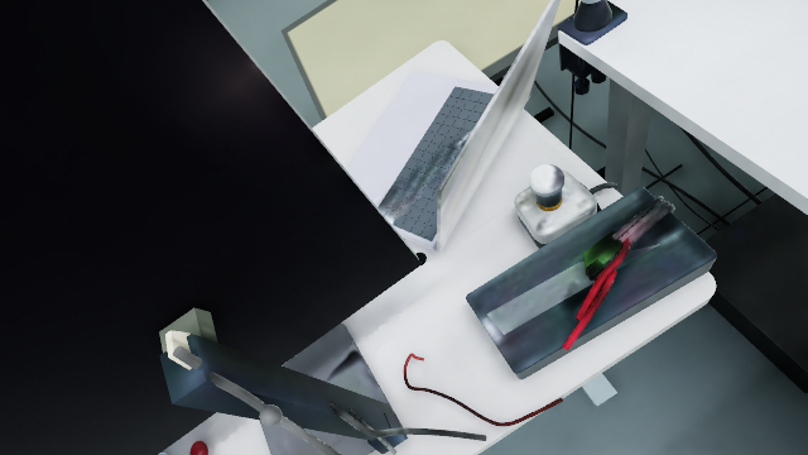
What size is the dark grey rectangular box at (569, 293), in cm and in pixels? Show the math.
Real size ≈ 23.8 cm
Edges: (493, 342), (683, 222)
Size in the image = √((683 - 493)² + (342 - 222)²) = 225 px
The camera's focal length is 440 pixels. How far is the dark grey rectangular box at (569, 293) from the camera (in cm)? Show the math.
Distance = focal length · real size / size in the image = 440 · 23.8 / 225 = 46.5 cm
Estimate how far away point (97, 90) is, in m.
0.177
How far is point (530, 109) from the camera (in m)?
1.569
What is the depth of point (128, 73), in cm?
17.9
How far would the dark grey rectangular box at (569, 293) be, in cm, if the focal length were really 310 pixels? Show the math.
Distance = focal length · real size / size in the image = 310 · 23.8 / 225 = 32.8 cm
